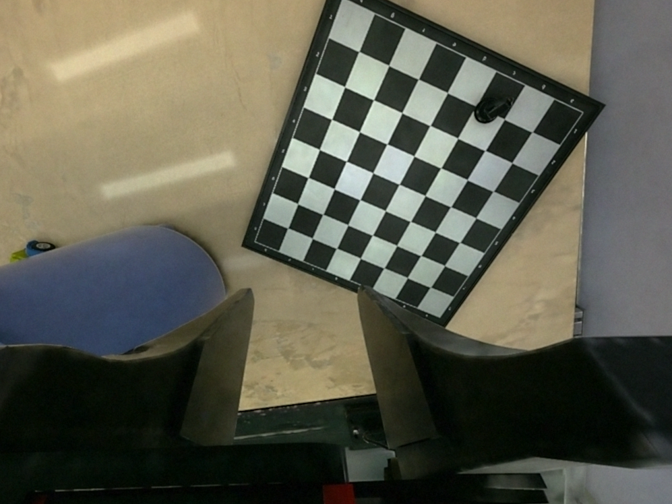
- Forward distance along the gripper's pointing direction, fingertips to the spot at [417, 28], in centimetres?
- around 28.5 centimetres
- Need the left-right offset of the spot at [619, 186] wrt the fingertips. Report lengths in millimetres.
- right by 389 millimetres
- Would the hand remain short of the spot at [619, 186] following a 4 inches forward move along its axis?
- yes
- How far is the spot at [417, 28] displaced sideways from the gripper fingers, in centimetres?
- right by 12.2 centimetres
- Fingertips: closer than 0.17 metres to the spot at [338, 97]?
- no
